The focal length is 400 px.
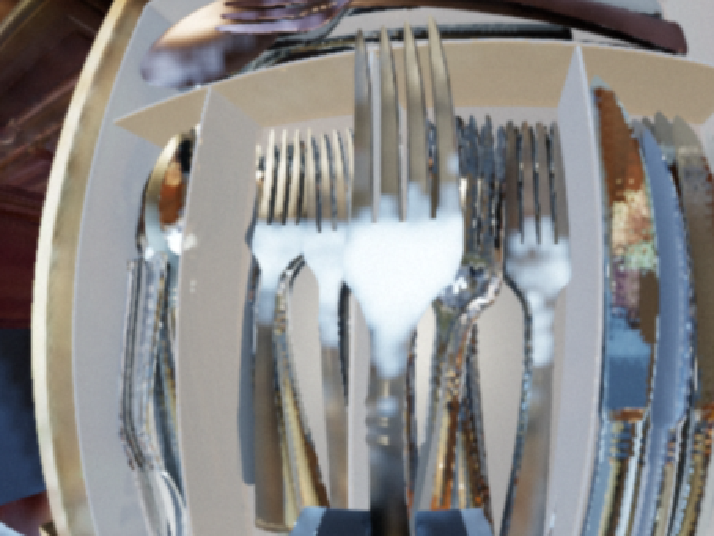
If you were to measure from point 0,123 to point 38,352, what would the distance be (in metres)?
0.42

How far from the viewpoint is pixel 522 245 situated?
0.13 metres

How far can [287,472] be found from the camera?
0.15 meters

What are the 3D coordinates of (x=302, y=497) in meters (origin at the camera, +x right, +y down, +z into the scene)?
(-0.025, 0.095, 0.145)

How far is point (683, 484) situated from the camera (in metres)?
0.09

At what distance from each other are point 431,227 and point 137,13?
225 millimetres

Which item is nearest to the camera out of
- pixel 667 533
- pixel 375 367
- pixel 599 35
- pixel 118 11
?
pixel 375 367

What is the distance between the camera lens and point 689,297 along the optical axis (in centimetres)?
10.0

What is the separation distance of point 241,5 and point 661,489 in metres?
0.27

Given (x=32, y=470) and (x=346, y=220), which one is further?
(x=32, y=470)

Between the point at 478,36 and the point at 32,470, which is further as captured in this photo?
the point at 32,470

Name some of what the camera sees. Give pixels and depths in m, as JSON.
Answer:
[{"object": "dark wooden drawer", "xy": [24, 106], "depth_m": 0.315}, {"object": "dinner fork", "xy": [537, 275], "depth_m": 0.126}, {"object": "open wooden drawer", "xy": [74, 150], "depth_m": 0.155}, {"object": "utensil", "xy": [288, 500], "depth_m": 0.150}, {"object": "table knife", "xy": [628, 412], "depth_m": 0.101}]

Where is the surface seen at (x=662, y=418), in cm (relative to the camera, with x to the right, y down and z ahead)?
(10.8, 5.2, 10.2)

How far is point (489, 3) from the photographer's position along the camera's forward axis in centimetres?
13.7

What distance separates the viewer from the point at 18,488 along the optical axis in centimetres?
20.1

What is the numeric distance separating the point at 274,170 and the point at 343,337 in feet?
0.26

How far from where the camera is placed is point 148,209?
18.5 centimetres

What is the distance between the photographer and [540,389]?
11.4 cm
